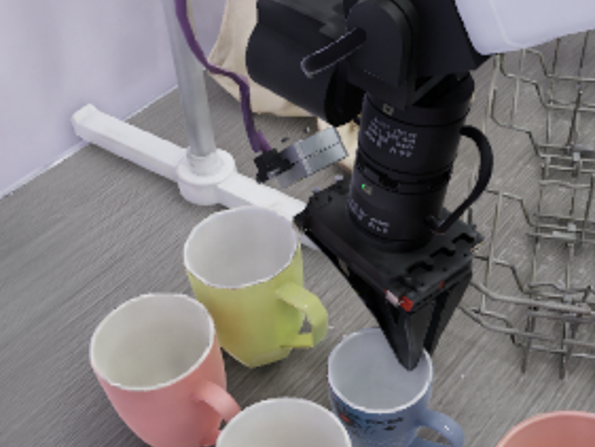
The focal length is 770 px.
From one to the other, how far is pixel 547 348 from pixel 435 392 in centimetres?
9.5

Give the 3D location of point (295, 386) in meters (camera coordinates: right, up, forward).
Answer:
(-0.001, -0.128, 0.606)

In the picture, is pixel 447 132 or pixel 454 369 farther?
pixel 454 369

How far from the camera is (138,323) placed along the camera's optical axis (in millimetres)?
562

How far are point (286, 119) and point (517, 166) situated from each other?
256mm

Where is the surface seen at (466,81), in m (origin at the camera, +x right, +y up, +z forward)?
(0.090, 0.075, 0.408)

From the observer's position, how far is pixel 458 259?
466 mm

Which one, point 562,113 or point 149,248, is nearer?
point 149,248

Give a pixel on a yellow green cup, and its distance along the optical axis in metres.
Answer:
(259, 310), 0.555 metres

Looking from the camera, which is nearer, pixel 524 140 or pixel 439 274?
pixel 439 274

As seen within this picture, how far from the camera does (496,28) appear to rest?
1.041 feet

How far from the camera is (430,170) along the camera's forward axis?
41.7cm

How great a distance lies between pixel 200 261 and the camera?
1.944ft

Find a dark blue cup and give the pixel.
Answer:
(380, 414)

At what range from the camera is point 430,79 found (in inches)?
14.73

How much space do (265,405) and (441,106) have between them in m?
0.214

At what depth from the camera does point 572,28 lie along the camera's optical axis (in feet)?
0.991

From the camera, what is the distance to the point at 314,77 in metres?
0.422

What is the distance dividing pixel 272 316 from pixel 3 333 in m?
0.259
